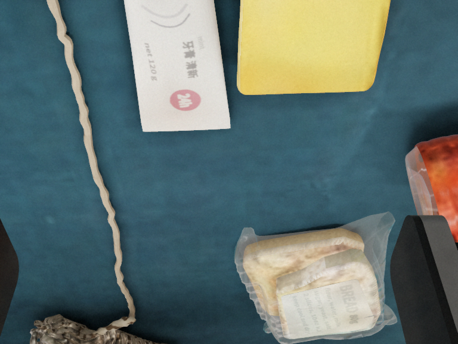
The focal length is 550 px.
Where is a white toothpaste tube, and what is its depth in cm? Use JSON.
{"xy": [169, 39], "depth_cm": 27.1}
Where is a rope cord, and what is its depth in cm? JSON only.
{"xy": [116, 240], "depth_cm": 40.7}
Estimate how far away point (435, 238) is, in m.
0.107
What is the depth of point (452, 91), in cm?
32.1
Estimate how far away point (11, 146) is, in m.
0.348
